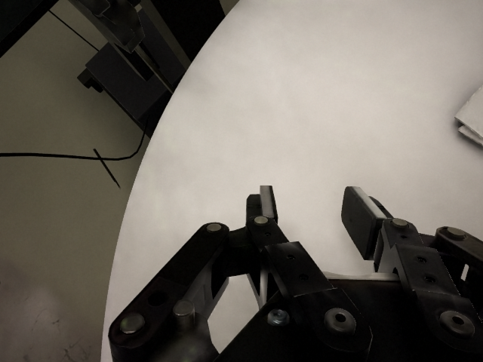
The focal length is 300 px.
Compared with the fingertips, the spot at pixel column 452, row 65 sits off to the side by 128 mm to the right.
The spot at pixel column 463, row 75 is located 177 mm from the end effector's fingertips.
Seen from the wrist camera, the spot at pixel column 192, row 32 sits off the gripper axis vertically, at 106 mm up.
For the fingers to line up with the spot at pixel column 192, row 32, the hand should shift 106 mm to the left.
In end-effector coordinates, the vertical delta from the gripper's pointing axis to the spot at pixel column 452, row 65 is 68 mm up.
